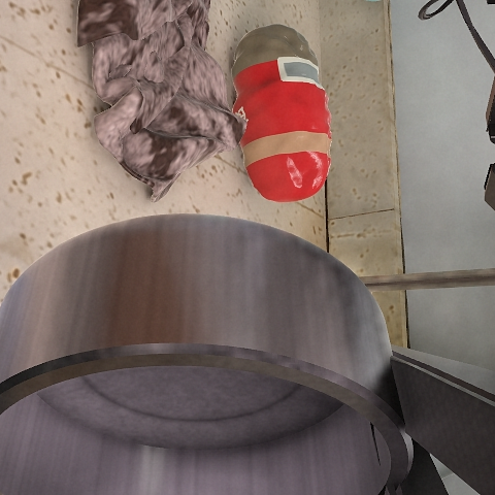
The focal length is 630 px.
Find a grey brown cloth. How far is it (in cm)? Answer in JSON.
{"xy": [141, 45], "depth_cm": 44.2}
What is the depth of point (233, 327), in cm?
7.0
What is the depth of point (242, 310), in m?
0.072
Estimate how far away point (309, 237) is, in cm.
67.7
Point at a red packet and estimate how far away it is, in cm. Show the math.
Position in the image: (277, 73)
Opposite edges: (263, 26), (301, 199)
Apparent span = sqrt((301 - 263)**2 + (199 - 26)**2) = 177 px
Physical span ~ 15.5 cm
Distance = focal length * physical span / apparent span = 630 * 15.5 / 177 = 55.2 cm
